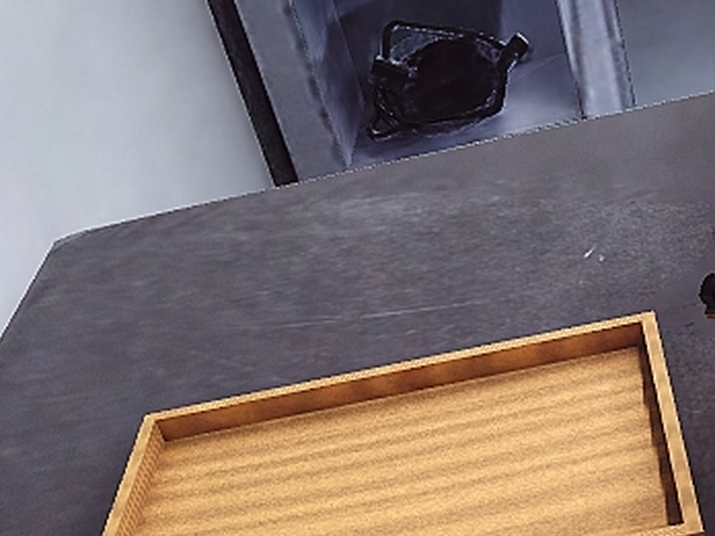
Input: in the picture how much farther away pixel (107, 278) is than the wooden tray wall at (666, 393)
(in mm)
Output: Approximately 394mm
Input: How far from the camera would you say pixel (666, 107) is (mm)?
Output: Approximately 1062mm
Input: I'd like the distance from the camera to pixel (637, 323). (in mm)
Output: Approximately 753mm
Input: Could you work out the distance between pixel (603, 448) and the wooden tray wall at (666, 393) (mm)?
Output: Approximately 45mm
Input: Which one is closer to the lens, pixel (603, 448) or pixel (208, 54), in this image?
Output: Pixel (603, 448)
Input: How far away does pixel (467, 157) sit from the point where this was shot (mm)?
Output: Approximately 1087mm
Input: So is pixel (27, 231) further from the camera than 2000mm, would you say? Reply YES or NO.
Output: NO
